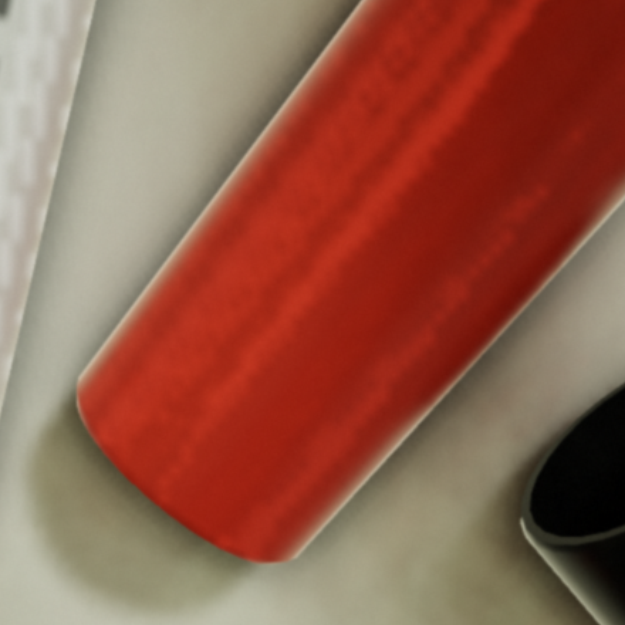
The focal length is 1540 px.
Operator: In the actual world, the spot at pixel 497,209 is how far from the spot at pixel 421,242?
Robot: roughly 4 mm
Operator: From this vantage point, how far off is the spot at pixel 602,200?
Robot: roughly 77 mm
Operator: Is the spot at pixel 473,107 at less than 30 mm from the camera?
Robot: no
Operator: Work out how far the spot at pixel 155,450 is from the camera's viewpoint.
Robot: roughly 77 mm
